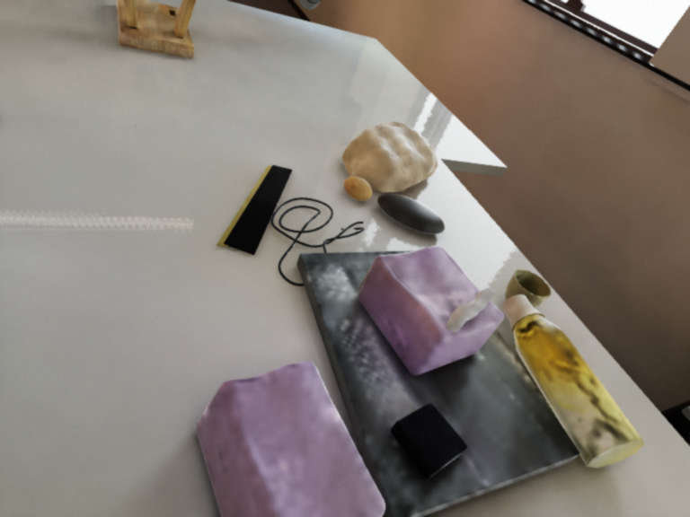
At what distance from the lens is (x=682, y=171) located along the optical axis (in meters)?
1.465

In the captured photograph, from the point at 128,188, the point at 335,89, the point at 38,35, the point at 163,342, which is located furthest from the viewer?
the point at 335,89

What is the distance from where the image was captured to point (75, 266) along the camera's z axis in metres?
0.455

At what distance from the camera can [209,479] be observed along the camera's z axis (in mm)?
347

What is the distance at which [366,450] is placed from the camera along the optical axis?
0.391 m

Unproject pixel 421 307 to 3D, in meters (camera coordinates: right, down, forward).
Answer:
(0.073, 0.047, 0.440)

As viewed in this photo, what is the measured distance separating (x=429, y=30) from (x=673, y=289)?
190.0 cm

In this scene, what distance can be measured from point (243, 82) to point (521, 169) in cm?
148.8

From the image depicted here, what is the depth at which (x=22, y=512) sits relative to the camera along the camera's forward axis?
0.973ft

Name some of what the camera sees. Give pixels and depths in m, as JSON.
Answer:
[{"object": "small black block", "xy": [427, 429], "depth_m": 0.400}]

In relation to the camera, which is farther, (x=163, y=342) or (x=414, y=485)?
(x=163, y=342)

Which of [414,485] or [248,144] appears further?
[248,144]

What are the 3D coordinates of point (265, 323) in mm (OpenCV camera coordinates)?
(-83, 68, 478)

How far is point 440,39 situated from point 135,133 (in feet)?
7.548

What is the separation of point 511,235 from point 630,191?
1.804 ft

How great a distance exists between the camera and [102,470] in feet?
1.079

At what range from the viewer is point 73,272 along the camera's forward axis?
449 millimetres

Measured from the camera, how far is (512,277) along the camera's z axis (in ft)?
2.047
